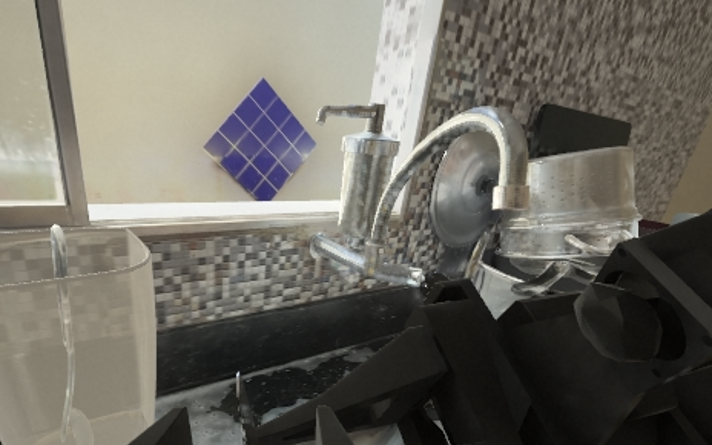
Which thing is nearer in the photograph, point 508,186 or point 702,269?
point 702,269

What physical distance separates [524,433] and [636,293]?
0.228ft

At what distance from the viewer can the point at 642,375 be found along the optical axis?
0.096 m

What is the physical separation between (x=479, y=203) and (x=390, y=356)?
700 mm

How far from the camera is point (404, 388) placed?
124mm

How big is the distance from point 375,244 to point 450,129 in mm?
167

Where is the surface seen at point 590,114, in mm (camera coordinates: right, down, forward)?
(505, -229, 970)

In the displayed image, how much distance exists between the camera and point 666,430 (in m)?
0.138

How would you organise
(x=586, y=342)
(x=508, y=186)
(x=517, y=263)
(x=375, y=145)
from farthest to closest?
(x=517, y=263), (x=375, y=145), (x=508, y=186), (x=586, y=342)

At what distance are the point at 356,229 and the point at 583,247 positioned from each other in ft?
1.144

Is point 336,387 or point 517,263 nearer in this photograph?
point 336,387

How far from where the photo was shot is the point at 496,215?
33.92 inches

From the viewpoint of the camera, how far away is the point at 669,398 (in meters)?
0.136

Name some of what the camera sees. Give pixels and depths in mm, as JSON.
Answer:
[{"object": "translucent jug", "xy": [32, 362], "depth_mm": 217}, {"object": "chrome tap", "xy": [365, 198], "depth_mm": 488}]

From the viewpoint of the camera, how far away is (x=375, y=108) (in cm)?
48.3

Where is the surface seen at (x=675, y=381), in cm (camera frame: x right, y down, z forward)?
(12.0, 6.3, 15.4)

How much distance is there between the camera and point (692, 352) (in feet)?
0.258

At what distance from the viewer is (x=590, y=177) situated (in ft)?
2.070
